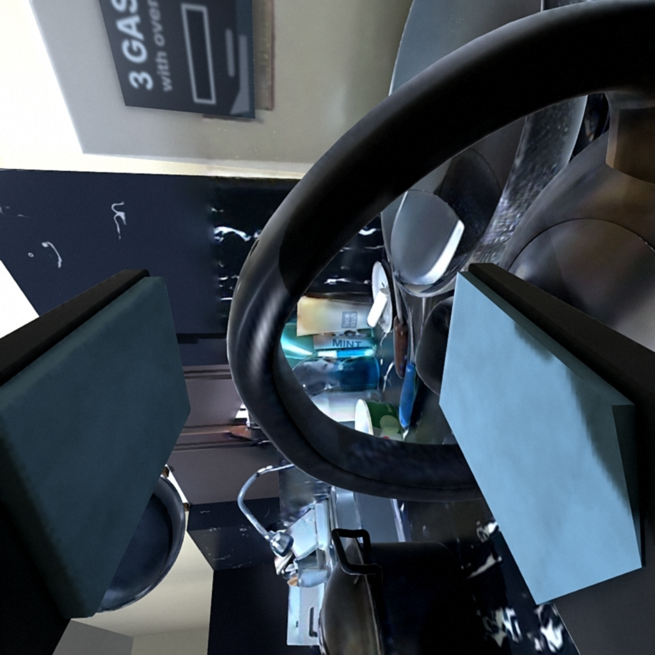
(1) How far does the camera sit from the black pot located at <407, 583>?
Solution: 366 millimeters
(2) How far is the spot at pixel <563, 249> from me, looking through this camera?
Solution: 125 millimeters
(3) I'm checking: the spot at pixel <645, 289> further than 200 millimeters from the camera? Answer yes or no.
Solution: no
